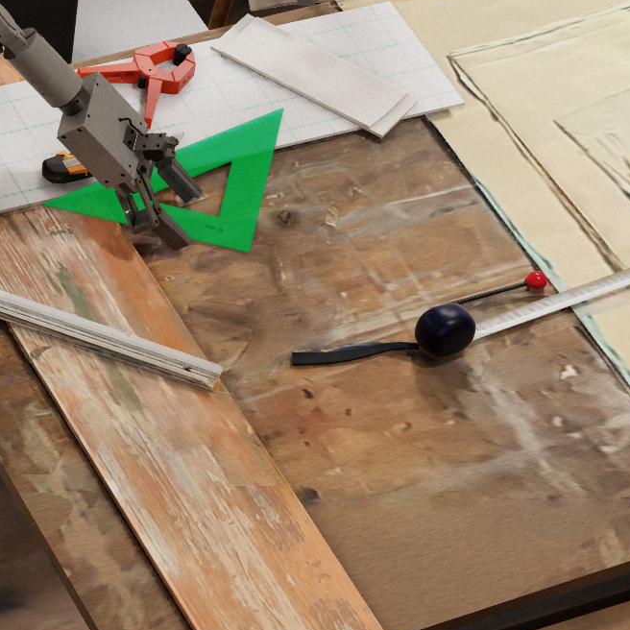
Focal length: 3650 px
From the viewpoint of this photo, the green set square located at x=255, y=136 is 4.33 meters away.
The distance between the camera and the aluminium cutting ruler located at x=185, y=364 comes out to 4.05 meters.
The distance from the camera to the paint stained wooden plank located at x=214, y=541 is 3.88 meters.
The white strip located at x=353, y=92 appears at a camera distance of 4.40 meters.
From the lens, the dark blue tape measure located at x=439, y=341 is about 4.09 meters away.
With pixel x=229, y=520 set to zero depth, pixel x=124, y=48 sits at 0.94 meters.
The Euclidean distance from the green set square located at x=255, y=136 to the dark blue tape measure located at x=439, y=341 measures 0.40 meters.
